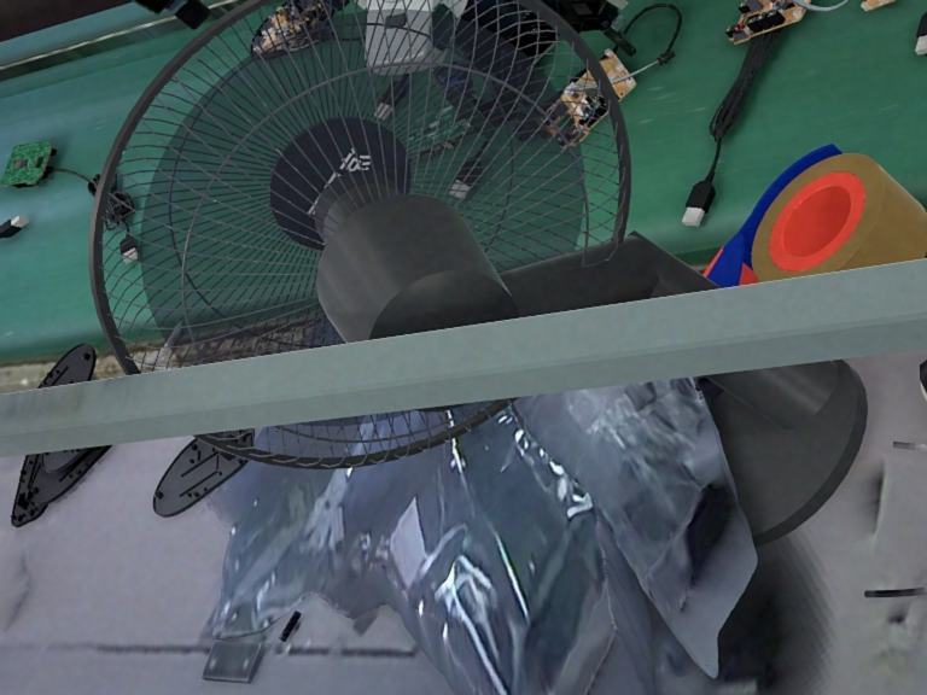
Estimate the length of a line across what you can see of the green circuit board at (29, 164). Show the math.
Physical size ~ 4.8 cm
Opposite edges: (21, 188), (37, 142)
Size in the image = sqrt((37 - 21)**2 + (188 - 142)**2) = 49 px
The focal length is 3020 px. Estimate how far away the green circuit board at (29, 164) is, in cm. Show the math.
Depth = focal length * physical size / size in the image = 3020 * 4.8 / 49 = 295.8 cm
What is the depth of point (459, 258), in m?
1.71
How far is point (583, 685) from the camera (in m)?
1.88
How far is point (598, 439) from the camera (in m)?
2.02
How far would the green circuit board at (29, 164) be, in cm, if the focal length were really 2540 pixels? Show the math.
Depth = focal length * physical size / size in the image = 2540 * 4.8 / 49 = 248.8 cm
